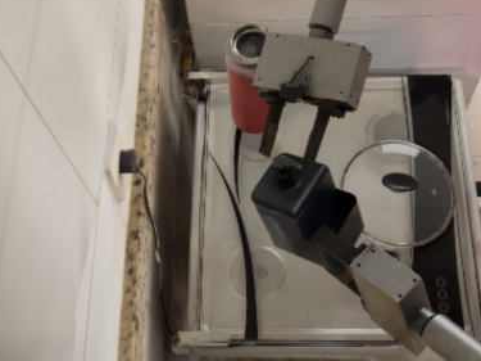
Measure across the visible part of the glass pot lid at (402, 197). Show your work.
True span ≈ 20.2 cm
Opposite edges: (376, 142), (424, 244)
Span in pixels = sqrt((424 - 376)^2 + (244 - 142)^2) = 113 px
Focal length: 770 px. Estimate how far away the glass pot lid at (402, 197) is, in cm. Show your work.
Distance = focal length * true span / span in pixels = 770 * 20.2 / 113 = 137.6 cm
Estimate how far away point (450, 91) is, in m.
1.469
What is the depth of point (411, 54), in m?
1.701
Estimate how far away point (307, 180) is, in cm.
107.6
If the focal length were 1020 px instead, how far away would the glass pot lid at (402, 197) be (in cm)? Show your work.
Distance = focal length * true span / span in pixels = 1020 * 20.2 / 113 = 182.3 cm
